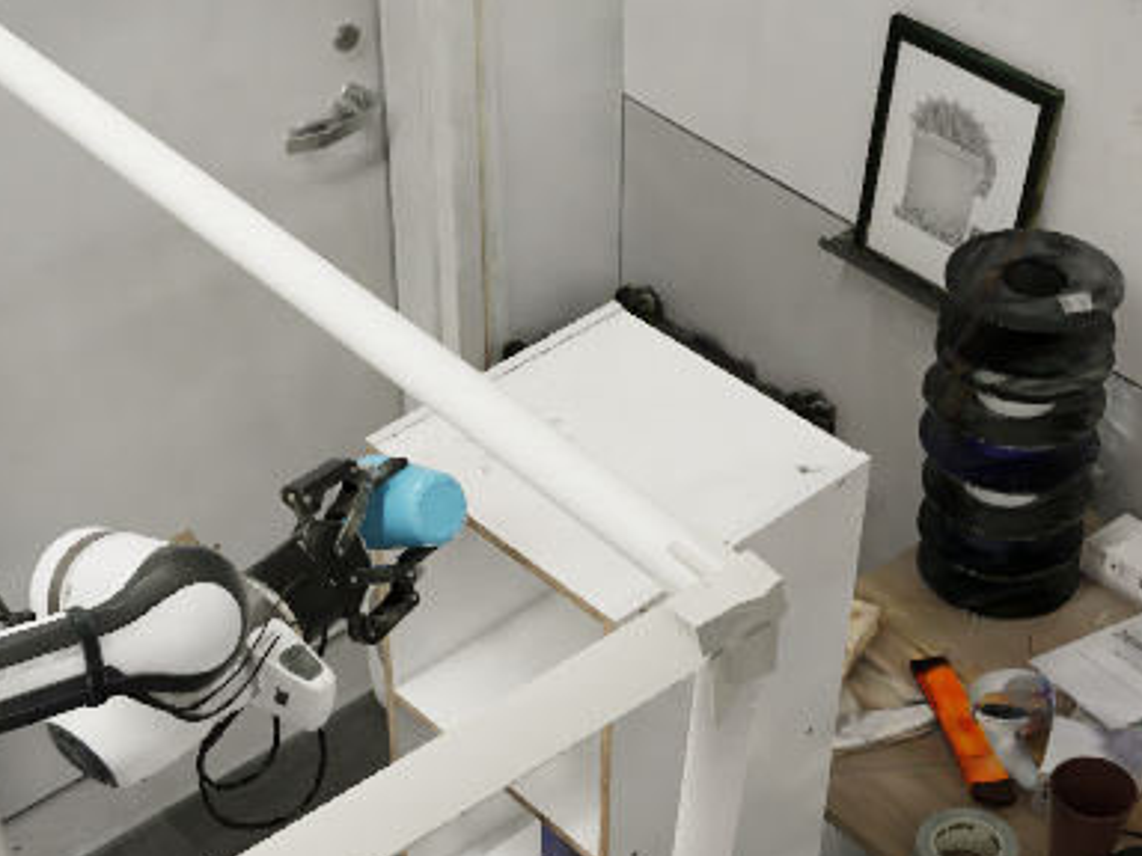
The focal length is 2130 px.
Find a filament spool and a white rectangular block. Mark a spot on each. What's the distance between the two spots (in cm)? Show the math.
Filament spool: pixel (976, 515), depth ≈ 253.4 cm
White rectangular block: pixel (1125, 554), depth ≈ 259.6 cm
Gap in the image plane ≈ 20.3 cm
Depth gap = 259.6 - 253.4 = 6.2 cm
Straight-line distance = sqrt(gap in the image plane^2 + depth gap^2) = sqrt(20.3^2 + 6.2^2) = 21.2 cm
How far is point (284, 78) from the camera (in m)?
2.935
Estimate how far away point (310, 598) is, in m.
1.578
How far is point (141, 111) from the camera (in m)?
2.817
